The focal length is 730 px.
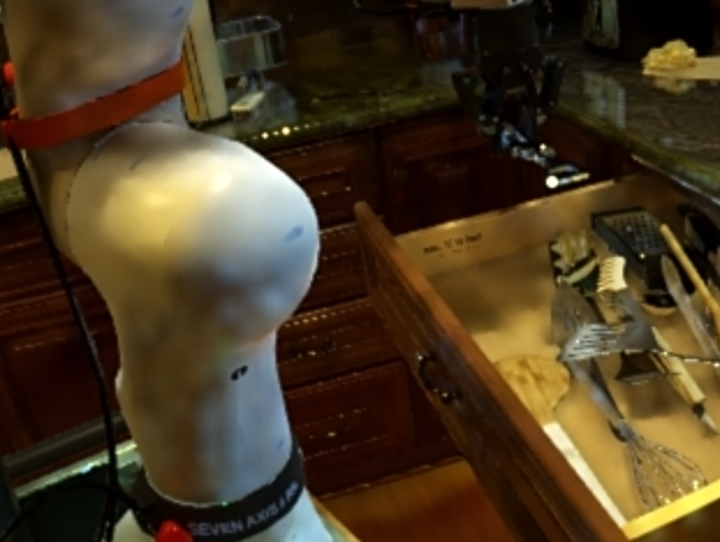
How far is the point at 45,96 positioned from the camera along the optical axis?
1.213 feet

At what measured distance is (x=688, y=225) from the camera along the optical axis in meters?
1.007

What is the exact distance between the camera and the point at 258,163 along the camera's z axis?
13.90 inches

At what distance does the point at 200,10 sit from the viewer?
4.053ft

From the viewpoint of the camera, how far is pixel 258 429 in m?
0.466

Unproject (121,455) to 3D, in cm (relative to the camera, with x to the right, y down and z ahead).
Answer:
(-25.9, 20.6, 76.1)

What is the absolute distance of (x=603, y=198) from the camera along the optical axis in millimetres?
1065

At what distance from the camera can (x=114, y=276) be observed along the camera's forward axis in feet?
1.168

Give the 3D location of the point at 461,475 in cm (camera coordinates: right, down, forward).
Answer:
(24.4, 49.4, 170.7)

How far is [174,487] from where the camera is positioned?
470 millimetres

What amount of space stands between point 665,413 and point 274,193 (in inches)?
21.35

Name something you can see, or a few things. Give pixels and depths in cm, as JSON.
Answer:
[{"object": "drawer", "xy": [357, 420], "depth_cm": 157.7}]
